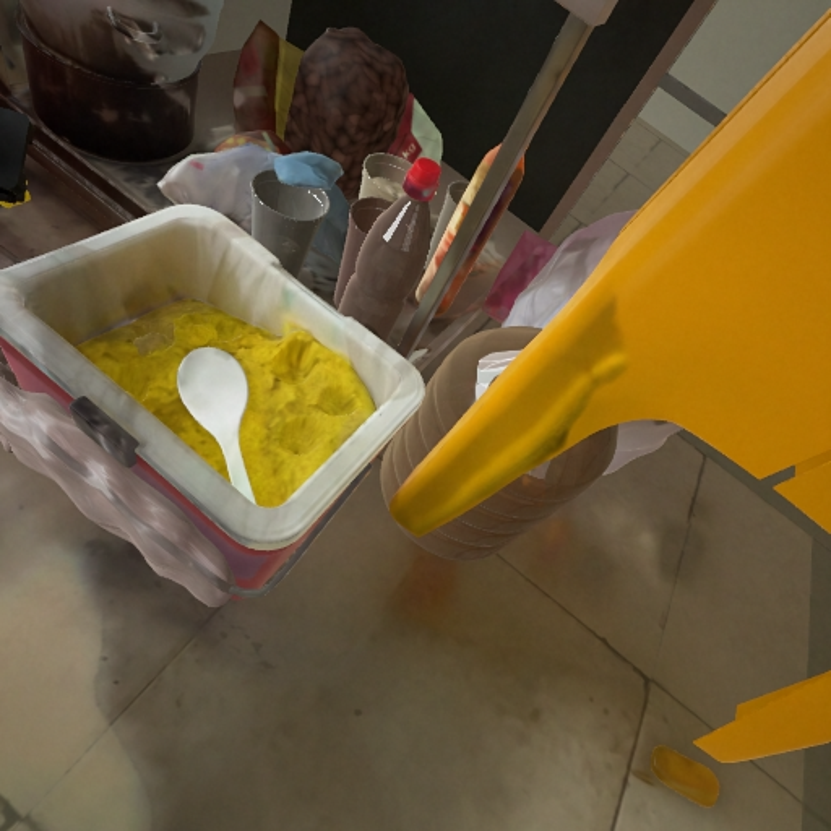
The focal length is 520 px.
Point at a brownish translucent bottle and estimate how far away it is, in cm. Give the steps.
Location: (380, 283)
Edge pixels: (360, 249), (418, 278)
Size in pixels = sqrt((418 - 360)^2 + (278 - 249)^2) = 65 px
Actual size: about 7.3 cm
Depth = focal length * actual size / size in pixels = 520 * 7.3 / 65 = 58.4 cm
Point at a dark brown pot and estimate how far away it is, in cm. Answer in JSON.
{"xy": [107, 107], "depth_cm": 68.8}
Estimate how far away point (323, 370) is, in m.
0.560
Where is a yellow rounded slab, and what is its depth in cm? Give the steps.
Location: (698, 791)
Edge pixels: (675, 791), (693, 761)
Size in pixels = sqrt((693 - 675)^2 + (791 - 761)^2) = 35 px
Actual size: about 4.4 cm
Depth = focal length * actual size / size in pixels = 520 * 4.4 / 35 = 65.4 cm
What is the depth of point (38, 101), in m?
0.709
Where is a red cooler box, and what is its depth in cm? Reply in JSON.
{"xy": [189, 249], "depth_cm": 57.4}
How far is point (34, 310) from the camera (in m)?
0.459
